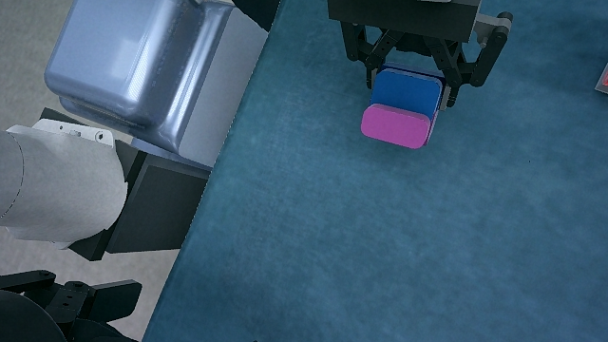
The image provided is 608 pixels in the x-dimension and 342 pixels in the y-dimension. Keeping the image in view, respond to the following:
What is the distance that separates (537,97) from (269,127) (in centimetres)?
31.7

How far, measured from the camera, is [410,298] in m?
0.428

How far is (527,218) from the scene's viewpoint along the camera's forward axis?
1.336ft

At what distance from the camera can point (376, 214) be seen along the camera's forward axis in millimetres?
453

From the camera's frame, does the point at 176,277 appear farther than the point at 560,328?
Yes

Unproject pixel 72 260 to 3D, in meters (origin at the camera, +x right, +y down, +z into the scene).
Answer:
(-0.917, 0.356, 1.514)

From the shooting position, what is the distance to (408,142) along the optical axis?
1.143 ft

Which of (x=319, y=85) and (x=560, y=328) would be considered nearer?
(x=560, y=328)

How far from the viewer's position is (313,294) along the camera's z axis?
0.459m

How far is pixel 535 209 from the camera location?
0.406 m

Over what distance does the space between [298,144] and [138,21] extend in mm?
311

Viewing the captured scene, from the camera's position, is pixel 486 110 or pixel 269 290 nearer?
pixel 486 110

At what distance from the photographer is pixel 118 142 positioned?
0.556 metres

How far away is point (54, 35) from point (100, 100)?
4.998ft

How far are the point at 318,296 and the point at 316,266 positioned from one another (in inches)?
1.39

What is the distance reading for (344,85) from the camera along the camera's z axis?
0.489 m

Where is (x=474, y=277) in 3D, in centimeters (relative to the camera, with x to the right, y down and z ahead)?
(18.4, 11.5, 41.3)
